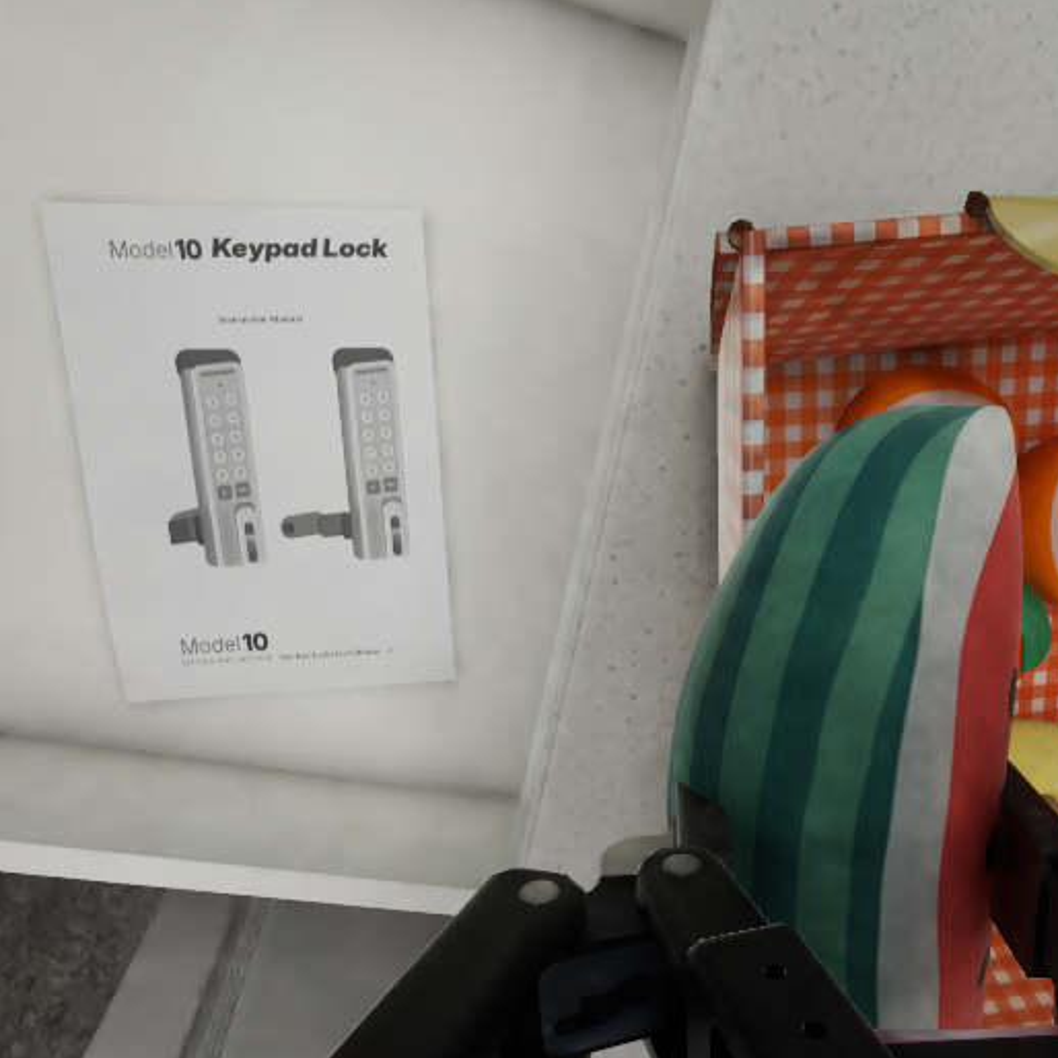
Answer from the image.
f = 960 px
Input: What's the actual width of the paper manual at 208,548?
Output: 0.150 m
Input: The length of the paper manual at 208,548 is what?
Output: 0.215 m
